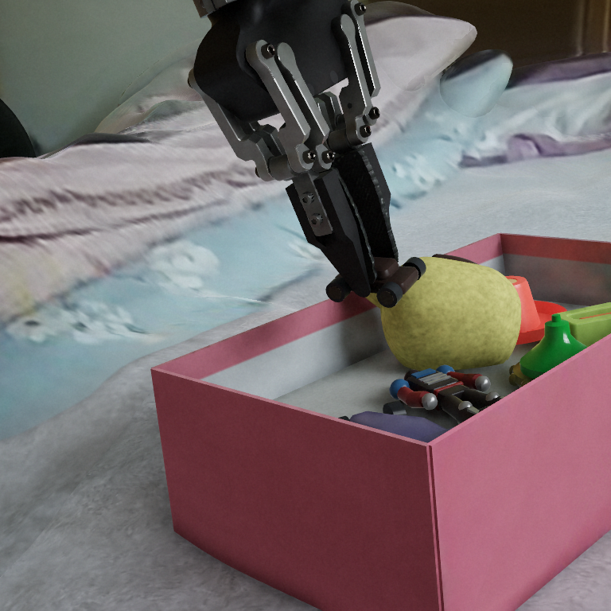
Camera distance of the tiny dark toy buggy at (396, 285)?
around 387 mm

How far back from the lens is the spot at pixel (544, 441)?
around 339 mm

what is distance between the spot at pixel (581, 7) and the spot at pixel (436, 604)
around 1990 mm

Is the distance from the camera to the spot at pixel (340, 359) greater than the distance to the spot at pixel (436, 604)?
yep

